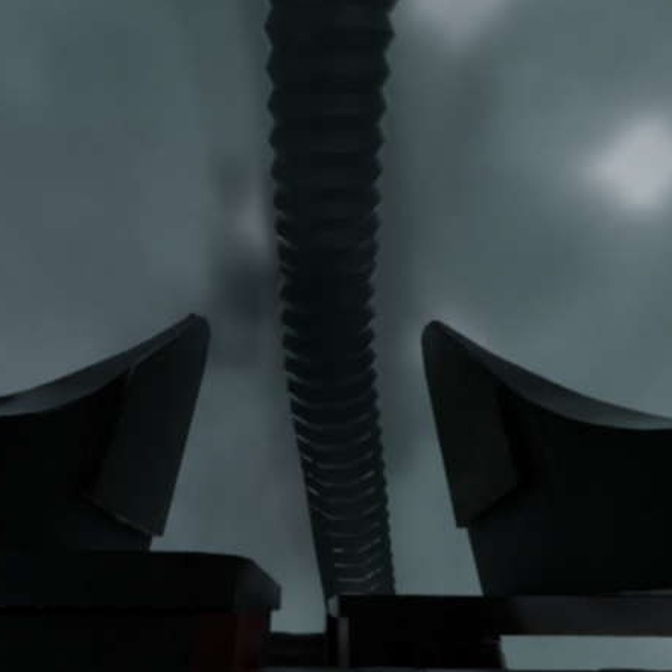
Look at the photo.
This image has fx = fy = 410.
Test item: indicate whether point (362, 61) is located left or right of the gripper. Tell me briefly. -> That's right.
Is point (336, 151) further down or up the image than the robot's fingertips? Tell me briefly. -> In the image, point (336, 151) appears further up.
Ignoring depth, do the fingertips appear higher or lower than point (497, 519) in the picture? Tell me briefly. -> The fingertips are higher in the picture.
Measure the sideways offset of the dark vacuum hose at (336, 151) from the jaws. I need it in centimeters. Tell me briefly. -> From here, 0.7 cm to the right.
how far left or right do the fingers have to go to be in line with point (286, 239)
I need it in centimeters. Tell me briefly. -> Probably 0.8 cm to the left.
